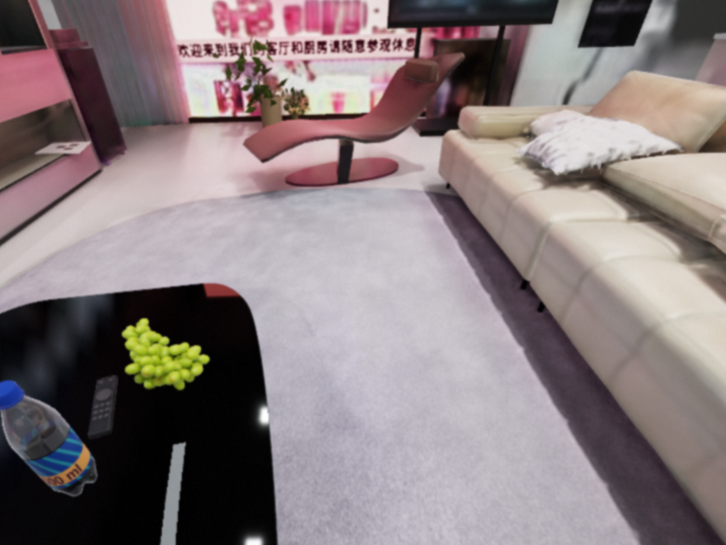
| distance from camera to the spot at [513, 421] | 111.8 cm |
| distance from camera to the spot at [437, 403] | 115.3 cm |
| distance from camera to the spot at [616, 167] | 164.2 cm |
